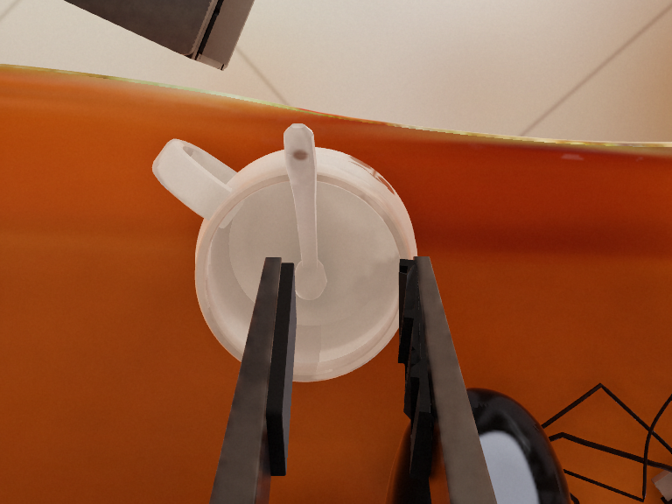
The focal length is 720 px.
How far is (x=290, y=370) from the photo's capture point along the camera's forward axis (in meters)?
0.154

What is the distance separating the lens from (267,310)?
15.4cm

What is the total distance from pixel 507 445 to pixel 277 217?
0.138 metres

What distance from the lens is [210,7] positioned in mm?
525

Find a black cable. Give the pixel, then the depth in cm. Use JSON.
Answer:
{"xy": [645, 460], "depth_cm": 29.6}

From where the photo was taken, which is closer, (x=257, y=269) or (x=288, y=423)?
(x=288, y=423)

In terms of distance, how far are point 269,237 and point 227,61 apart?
39.2 cm

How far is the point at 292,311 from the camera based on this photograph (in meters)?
0.164

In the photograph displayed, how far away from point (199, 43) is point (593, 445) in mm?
397

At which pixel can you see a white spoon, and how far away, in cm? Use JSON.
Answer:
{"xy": [303, 181], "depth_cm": 24.0}

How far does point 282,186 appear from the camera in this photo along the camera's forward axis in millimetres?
320

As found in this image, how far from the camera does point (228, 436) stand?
12.6cm

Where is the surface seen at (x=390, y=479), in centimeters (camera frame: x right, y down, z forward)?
(2.4, 10.0, 31.6)

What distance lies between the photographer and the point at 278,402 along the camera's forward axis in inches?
5.25

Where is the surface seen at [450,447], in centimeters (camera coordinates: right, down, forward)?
(2.0, 3.4, 12.4)

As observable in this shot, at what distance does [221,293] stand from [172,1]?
0.301 meters

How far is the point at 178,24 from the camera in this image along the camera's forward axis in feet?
1.714

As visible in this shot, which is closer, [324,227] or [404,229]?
[404,229]

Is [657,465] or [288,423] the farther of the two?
[657,465]
